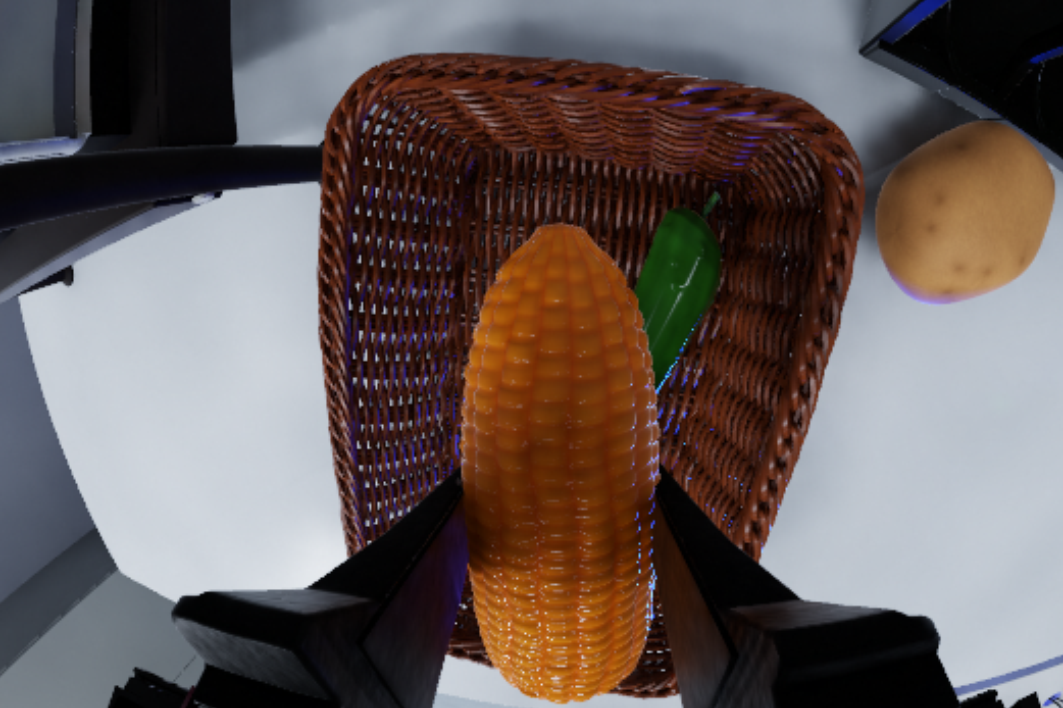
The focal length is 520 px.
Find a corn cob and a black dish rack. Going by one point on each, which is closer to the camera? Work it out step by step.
Corn cob: at (537, 547), depth ≈ 10.6 cm
Black dish rack: at (939, 17), depth ≈ 14.5 cm
Compare the depths: 10.6 < 14.5
Closer to the camera: corn cob
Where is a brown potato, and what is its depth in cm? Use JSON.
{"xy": [978, 217], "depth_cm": 14.4}
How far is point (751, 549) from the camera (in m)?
0.196
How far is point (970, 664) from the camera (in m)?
0.282
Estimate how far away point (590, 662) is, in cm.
11.4
